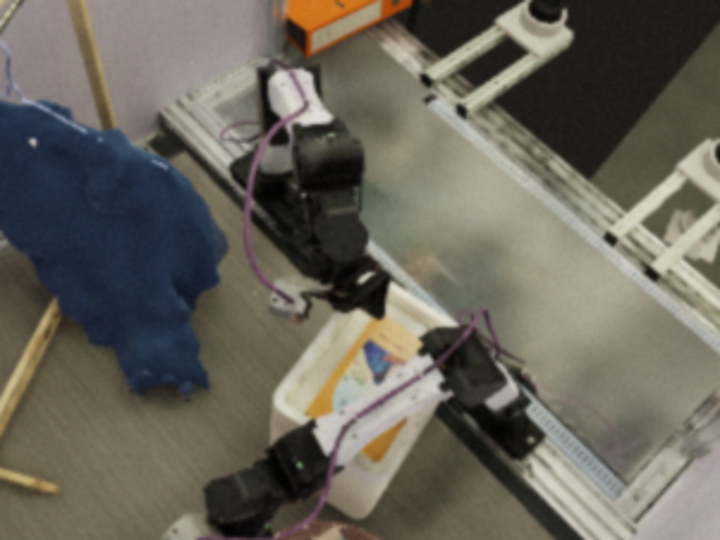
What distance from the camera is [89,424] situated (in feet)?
4.24

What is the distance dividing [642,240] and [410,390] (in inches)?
34.52

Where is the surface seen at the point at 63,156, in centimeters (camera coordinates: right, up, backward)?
(-43.5, 16.6, -113.8)

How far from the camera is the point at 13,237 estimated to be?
4.175 feet

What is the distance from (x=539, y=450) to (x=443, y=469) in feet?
0.59

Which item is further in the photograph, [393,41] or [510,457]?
[393,41]

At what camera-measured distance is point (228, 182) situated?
1587 mm

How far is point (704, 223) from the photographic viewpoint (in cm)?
163.2

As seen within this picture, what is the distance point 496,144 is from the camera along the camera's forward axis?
5.604ft

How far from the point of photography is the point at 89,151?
3.539 ft

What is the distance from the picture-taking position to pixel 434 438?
4.419 ft

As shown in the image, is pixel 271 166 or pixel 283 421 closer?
pixel 283 421

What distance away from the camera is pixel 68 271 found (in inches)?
51.13

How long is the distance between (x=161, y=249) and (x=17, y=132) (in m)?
0.26

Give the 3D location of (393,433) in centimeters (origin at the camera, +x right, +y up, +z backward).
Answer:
(4.8, -23.4, -108.8)

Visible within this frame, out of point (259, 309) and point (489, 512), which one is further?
point (259, 309)

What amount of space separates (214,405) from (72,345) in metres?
0.28

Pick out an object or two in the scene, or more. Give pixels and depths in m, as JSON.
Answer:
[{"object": "white container", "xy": [314, 388], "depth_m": 1.110}]
